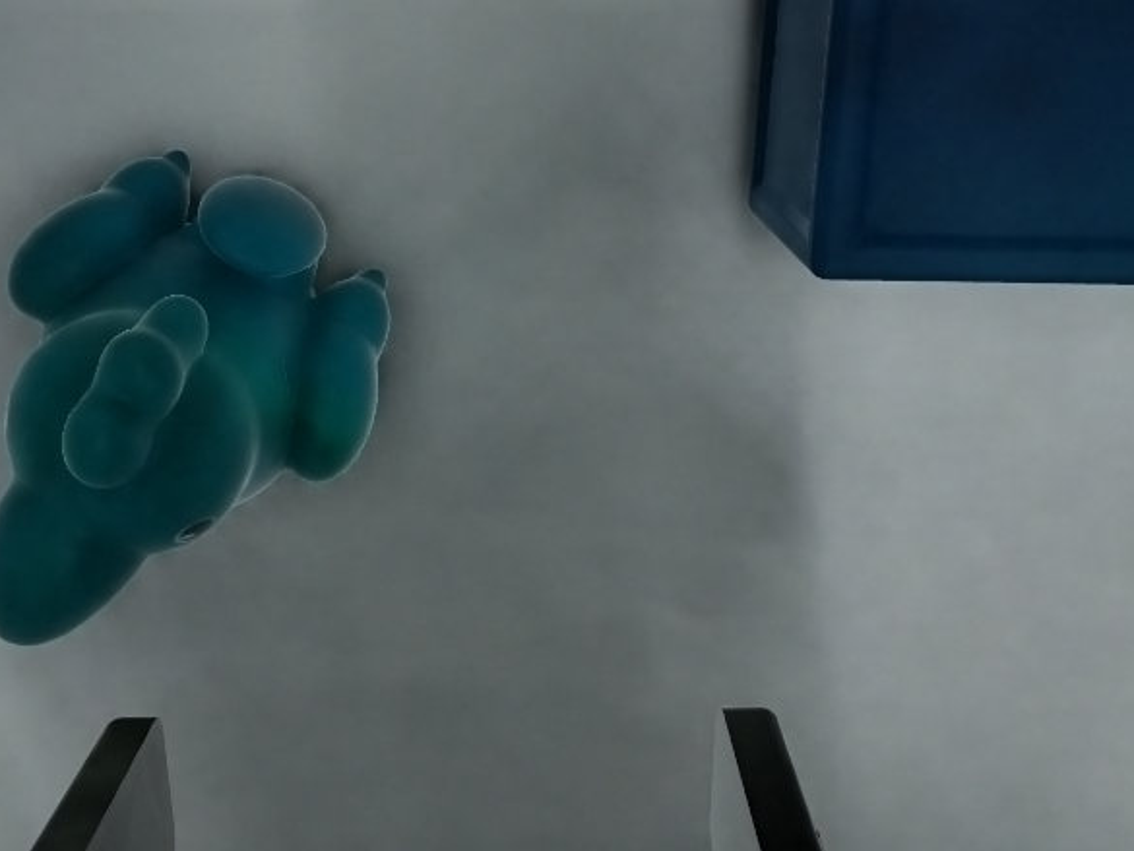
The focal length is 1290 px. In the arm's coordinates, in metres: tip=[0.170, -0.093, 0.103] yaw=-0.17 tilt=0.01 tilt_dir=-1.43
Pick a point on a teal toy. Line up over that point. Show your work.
Teal toy: at (123, 472)
Spot straight below the gripper: (474, 502)
Offset right in the picture ≈ -0.041 m
Offset up in the picture ≈ 0.034 m
Picture right, in the arm's axes = (cos(yaw), sin(yaw)) = (cos(-0.17), sin(-0.17)) = (0.986, -0.169)
Picture up, in the arm's axes = (-sin(yaw), cos(yaw)) = (0.169, 0.986)
Move = offset right × picture right + offset up × picture up = -0.041 × (0.986, -0.169) + 0.034 × (0.169, 0.986) = (-0.035, 0.040) m
New position = tip + move = (0.170, -0.093) + (-0.035, 0.040) = (0.135, -0.053) m
Distance to move = √((-0.035)² + 0.040²) = 0.053 m
Already lined up (within 0.02 m)? 0.053 ≥ 0.02, so no
